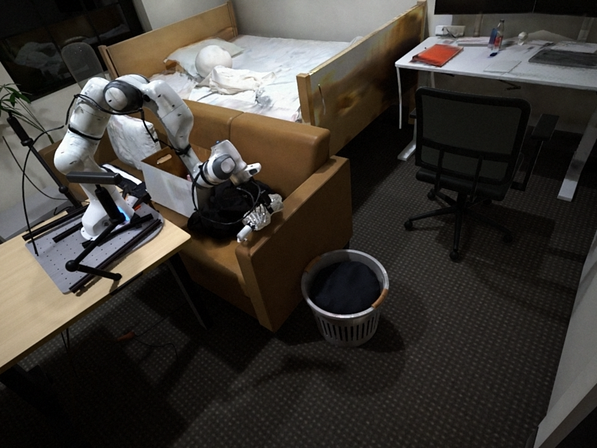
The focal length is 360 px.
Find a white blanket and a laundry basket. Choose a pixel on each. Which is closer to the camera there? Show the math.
White blanket: at (235, 81), depth ≈ 274.5 cm
Laundry basket: at (308, 279), depth ≈ 183.2 cm
Depths: 183.2 < 274.5
Answer: laundry basket
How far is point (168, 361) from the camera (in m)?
1.91
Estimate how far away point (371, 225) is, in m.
2.48
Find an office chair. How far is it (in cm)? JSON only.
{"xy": [452, 143], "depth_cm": 181.1}
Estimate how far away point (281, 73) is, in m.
2.97
